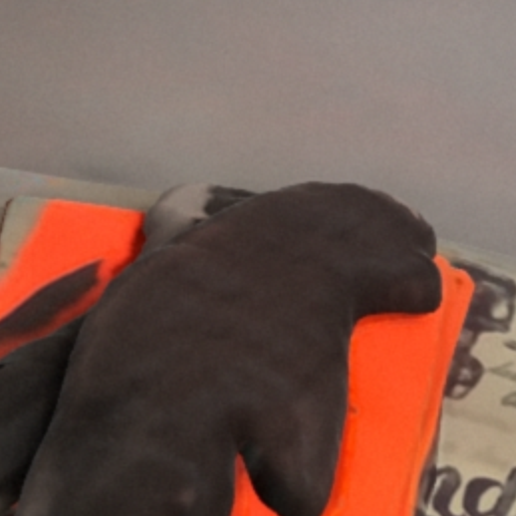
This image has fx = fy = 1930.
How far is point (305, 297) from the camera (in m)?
0.816
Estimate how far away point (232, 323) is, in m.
0.802
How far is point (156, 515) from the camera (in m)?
0.756
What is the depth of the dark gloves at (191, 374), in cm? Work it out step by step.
True size ≈ 12.1 cm
Edge pixels: (87, 315), (338, 457)
Apparent size = sqrt((338 - 87)^2 + (457 - 315)^2) = 288 px
Distance = focal length * true size / apparent size = 1930 * 12.1 / 288 = 81.1 cm
